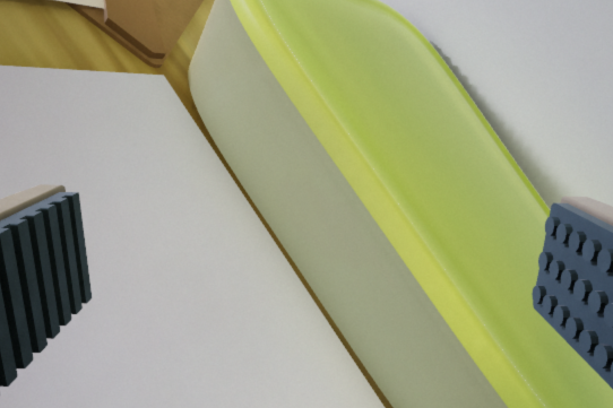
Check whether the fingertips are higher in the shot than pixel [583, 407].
yes
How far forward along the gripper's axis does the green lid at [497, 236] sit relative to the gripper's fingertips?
about 20.1 cm
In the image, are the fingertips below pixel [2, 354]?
no
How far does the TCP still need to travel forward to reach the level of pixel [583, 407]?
about 12.4 cm
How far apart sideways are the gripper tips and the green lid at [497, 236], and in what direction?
11.4 cm right
